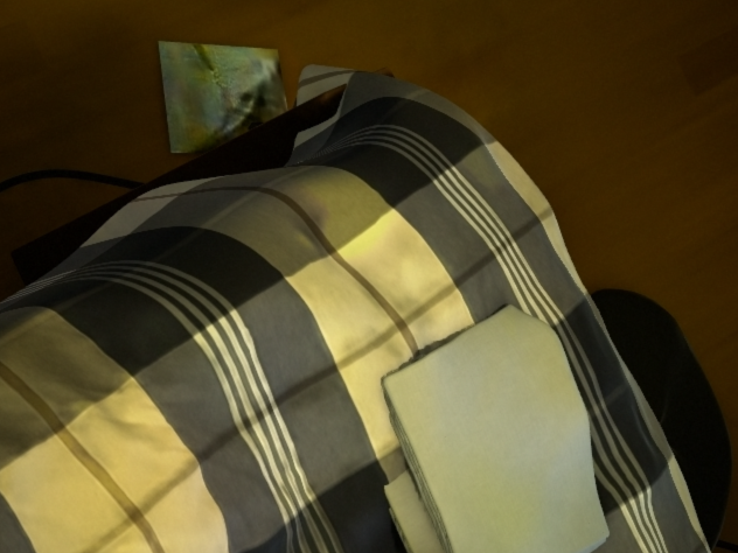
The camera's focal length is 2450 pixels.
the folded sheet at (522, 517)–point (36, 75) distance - 3 feet
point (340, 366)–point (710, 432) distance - 4 feet
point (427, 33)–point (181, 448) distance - 4 feet
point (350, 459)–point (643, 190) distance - 5 feet
